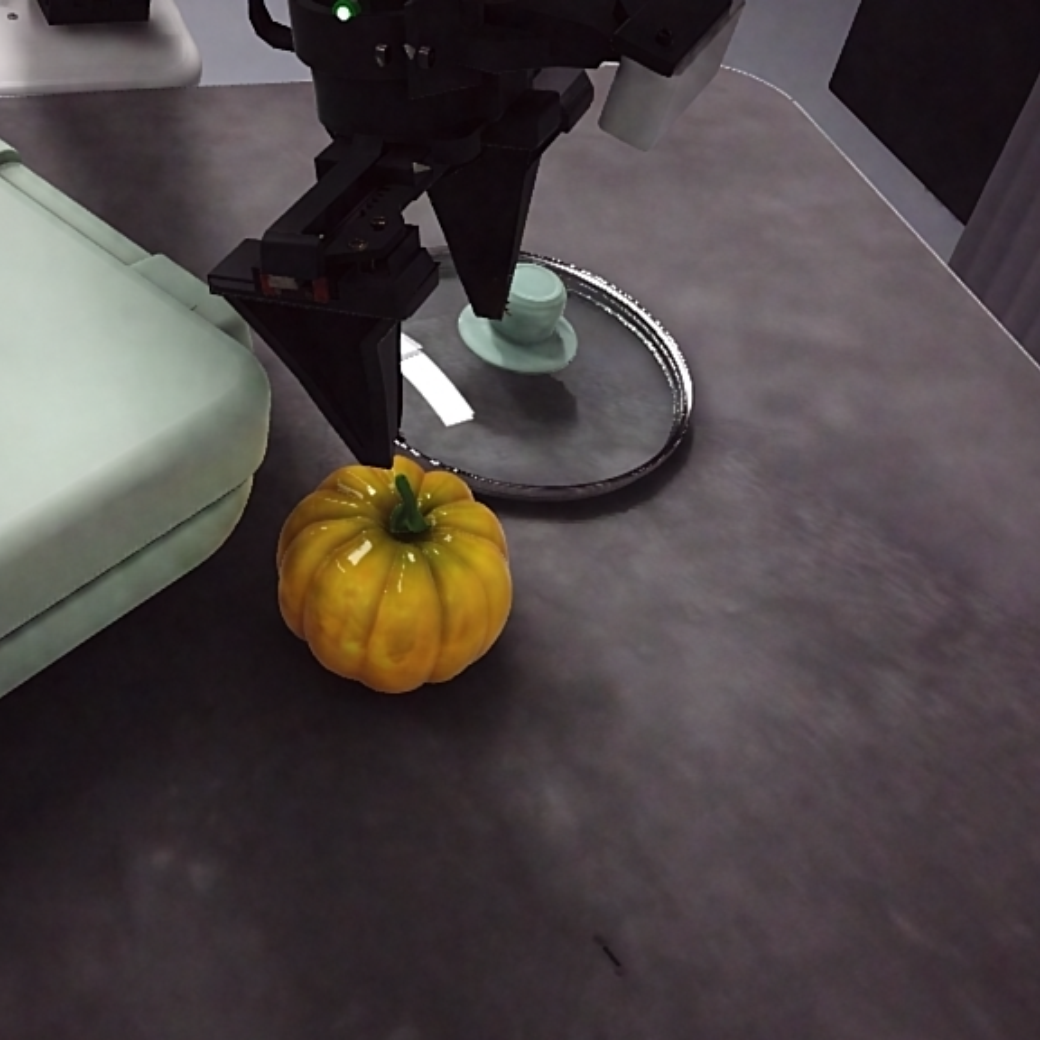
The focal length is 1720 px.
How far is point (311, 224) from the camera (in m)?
0.460
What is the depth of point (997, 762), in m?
0.624
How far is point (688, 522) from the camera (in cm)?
68.6
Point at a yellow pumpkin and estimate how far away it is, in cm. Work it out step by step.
Pixel: (421, 567)
Edges: (316, 488), (474, 662)
Span in pixels = sqrt((474 - 316)^2 + (662 - 488)^2) = 235 px
Real span ≈ 8.0 cm
Depth = focal length * real span / span in pixels = 1720 * 8.0 / 235 = 58.6 cm
